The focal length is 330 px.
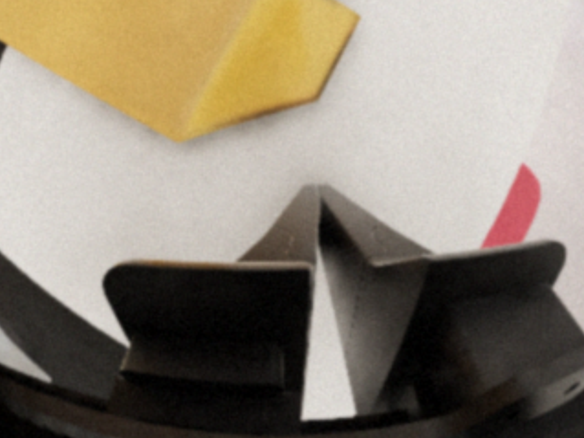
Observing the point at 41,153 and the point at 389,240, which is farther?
the point at 41,153

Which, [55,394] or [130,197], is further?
[130,197]

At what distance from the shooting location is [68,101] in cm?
11.2

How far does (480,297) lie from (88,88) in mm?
142

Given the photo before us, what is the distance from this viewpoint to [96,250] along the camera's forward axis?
0.419ft

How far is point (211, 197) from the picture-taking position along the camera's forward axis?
0.406ft

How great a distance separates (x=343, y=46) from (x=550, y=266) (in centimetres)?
9.9

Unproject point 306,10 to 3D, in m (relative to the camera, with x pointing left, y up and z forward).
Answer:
(-0.006, 0.076, 0.103)

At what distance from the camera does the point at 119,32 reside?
10.2 cm

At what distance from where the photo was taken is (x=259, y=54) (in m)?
0.11

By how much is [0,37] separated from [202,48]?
0.11 metres

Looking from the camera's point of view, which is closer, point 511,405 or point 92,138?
point 511,405

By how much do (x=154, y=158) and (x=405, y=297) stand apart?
0.351 feet

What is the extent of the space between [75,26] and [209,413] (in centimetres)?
14.6

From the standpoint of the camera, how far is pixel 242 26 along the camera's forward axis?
0.10m

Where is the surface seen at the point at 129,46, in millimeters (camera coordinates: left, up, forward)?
(64, 65, 104)

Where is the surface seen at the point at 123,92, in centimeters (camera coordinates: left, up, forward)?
(6.5, 4.7, 10.8)

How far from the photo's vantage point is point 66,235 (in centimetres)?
12.6

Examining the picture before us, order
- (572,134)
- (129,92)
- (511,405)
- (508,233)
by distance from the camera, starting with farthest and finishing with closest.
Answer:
(572,134) > (508,233) > (129,92) > (511,405)

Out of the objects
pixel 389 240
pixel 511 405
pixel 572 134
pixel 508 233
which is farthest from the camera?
pixel 572 134

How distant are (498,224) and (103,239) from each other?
525mm

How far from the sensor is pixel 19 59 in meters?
0.10

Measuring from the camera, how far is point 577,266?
0.99m
